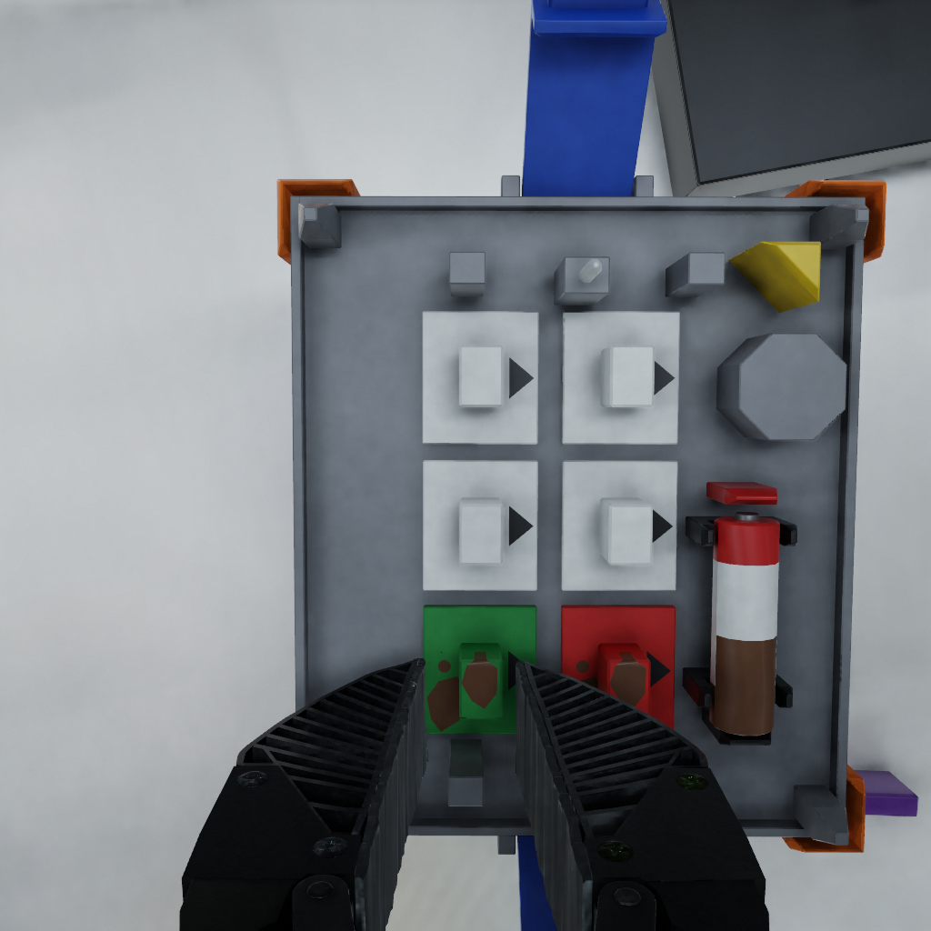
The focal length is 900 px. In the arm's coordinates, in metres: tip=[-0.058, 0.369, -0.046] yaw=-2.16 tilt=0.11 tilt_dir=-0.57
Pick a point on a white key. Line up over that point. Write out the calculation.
White key: pixel (462, 498)
Where the gripper would land: (471, 705)
Offset right in the picture ≈ -0.002 m
Offset up in the picture ≈ 0.047 m
Picture right, in the arm's axes = (cos(yaw), sin(yaw)) = (cos(-2.16), sin(-2.16)) = (-0.556, -0.831)
Picture up, in the arm's axes = (-sin(yaw), cos(yaw)) = (0.831, -0.556)
Move = offset right × picture right + offset up × picture up = -0.002 × (-0.556, -0.831) + 0.047 × (0.831, -0.556) = (0.040, -0.024) m
Goal = tip + move = (-0.058, 0.369) + (0.040, -0.024) = (-0.018, 0.345) m
Length of the move = √(0.040² + (-0.024)²) = 0.047 m
Lined up before moving (within 0.02 m)? 0.047 ≥ 0.02, so no
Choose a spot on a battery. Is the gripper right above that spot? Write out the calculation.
Battery: pixel (749, 534)
Where the gripper would land: (471, 705)
Offset right in the picture ≈ 0.062 m
Offset up in the picture ≈ 0.041 m
Picture right, in the arm's axes = (cos(yaw), sin(yaw)) = (cos(-2.16), sin(-2.16)) = (-0.556, -0.831)
Picture up, in the arm's axes = (-sin(yaw), cos(yaw)) = (0.831, -0.556)
Move = offset right × picture right + offset up × picture up = 0.062 × (-0.556, -0.831) + 0.041 × (0.831, -0.556) = (0.000, -0.074) m
Goal = tip + move = (-0.058, 0.369) + (0.000, -0.074) = (-0.058, 0.295) m
Length of the move = √(0.000² + (-0.074)²) = 0.074 m
Lined up (within 0.02 m)? 0.074 ≥ 0.02, so no
